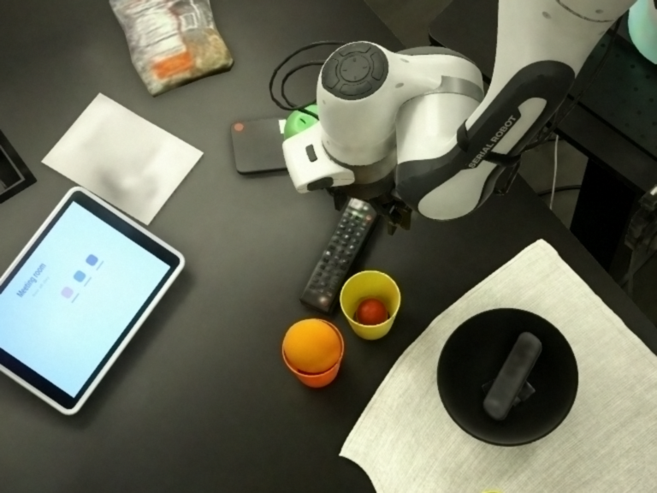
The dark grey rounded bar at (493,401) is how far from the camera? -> about 1.6 m
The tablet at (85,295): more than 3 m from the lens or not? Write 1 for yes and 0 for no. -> 0
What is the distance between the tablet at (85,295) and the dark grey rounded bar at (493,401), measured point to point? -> about 0.6 m
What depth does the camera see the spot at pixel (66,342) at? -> about 1.7 m
